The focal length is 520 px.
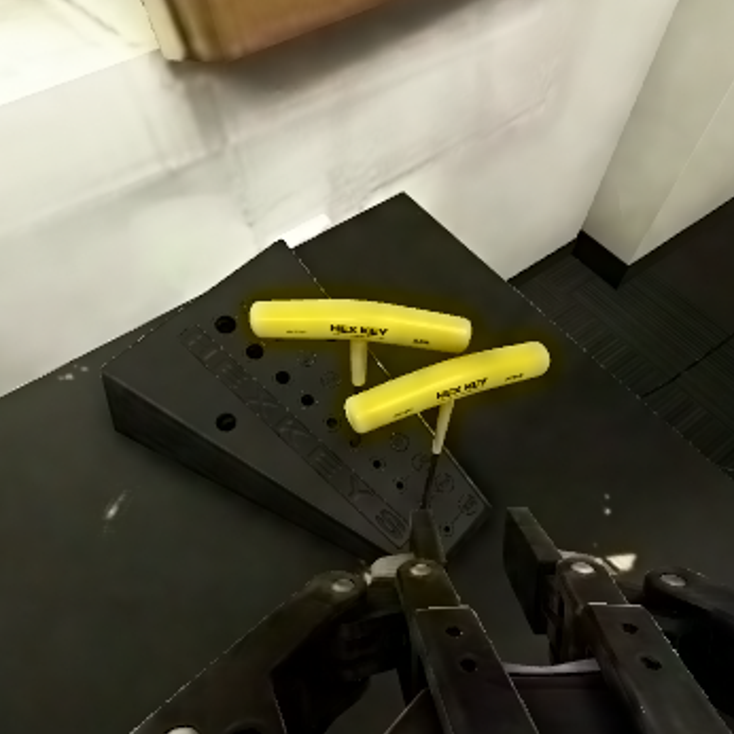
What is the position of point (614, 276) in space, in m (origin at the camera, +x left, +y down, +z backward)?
(-0.626, -0.183, -1.339)

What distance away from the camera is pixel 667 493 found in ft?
0.892

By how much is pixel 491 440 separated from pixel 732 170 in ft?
4.414

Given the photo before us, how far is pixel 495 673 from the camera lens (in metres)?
0.074

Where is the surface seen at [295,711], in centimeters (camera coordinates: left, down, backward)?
(1.3, 6.8, -9.0)

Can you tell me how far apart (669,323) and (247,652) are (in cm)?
142.7

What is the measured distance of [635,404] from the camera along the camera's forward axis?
12.05 inches

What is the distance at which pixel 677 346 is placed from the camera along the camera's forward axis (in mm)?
1242

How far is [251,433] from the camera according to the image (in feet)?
0.861

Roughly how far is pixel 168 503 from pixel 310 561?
0.085m

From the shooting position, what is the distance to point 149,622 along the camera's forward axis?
239 millimetres

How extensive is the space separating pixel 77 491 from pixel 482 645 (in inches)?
10.58

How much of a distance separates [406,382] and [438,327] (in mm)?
24

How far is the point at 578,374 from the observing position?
1.048 ft

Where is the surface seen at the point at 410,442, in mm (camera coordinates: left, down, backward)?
(-24, 48, -270)

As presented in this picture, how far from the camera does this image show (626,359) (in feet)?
4.013

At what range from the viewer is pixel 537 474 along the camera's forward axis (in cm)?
28.0
